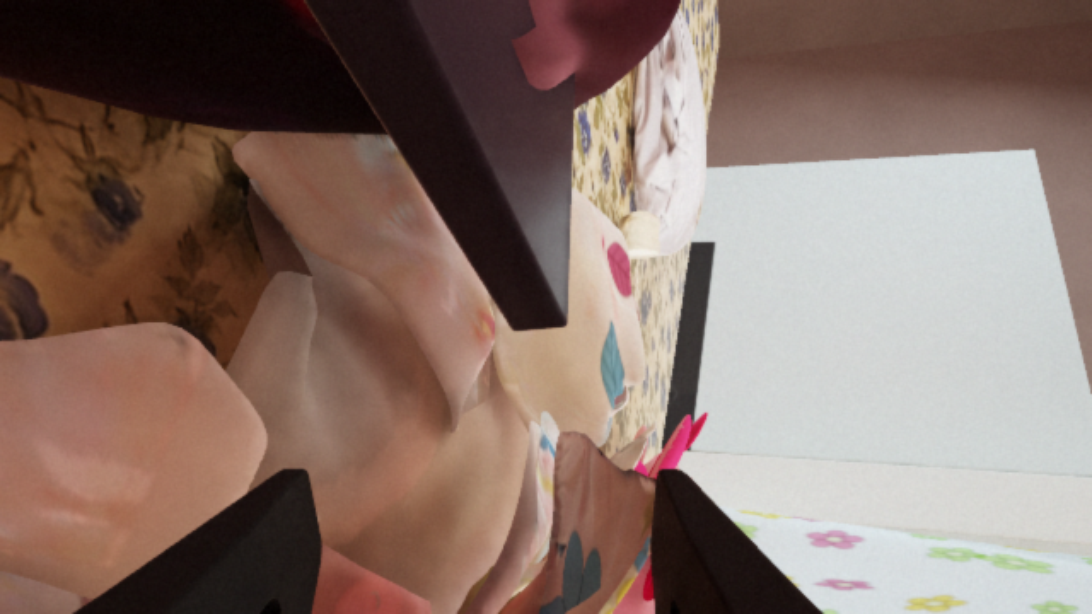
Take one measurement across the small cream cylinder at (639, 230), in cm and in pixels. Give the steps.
True span ≈ 3.6 cm
Edges: (639, 211), (639, 258)
Span in the image = 258 - 211 = 47 px
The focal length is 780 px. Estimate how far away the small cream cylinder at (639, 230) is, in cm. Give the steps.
Depth = focal length * true span / span in the image = 780 * 3.6 / 47 = 59.7 cm
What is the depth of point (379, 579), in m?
0.222
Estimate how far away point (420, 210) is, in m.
0.223
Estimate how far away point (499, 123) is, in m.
0.123
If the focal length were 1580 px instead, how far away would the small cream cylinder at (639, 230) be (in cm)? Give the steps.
Depth = focal length * true span / span in the image = 1580 * 3.6 / 47 = 121.0 cm
